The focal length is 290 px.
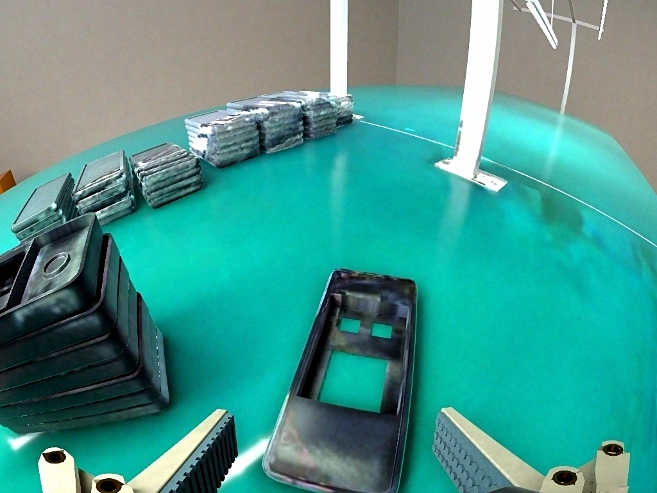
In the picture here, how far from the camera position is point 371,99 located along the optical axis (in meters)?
0.84

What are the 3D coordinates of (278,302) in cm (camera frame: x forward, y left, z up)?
(17.9, 3.1, -3.5)

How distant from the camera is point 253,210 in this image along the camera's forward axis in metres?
0.27

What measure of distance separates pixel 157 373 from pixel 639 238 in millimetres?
541

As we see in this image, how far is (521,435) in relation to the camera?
10.0cm

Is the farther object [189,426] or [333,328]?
[333,328]

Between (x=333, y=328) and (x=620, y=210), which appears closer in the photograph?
(x=333, y=328)

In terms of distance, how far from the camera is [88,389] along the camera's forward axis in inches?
3.28

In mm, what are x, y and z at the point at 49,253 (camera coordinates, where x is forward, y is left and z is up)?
(87, 126, -3)

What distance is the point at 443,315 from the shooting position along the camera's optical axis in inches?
6.61

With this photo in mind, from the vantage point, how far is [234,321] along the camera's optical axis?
6.51 inches

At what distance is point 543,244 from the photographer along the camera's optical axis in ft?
0.74

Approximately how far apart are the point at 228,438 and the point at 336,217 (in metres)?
0.20

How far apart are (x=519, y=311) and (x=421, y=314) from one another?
0.244ft

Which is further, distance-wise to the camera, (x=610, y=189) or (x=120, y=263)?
(x=610, y=189)

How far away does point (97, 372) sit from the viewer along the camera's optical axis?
83mm

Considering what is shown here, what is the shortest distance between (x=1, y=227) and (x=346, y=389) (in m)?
0.62
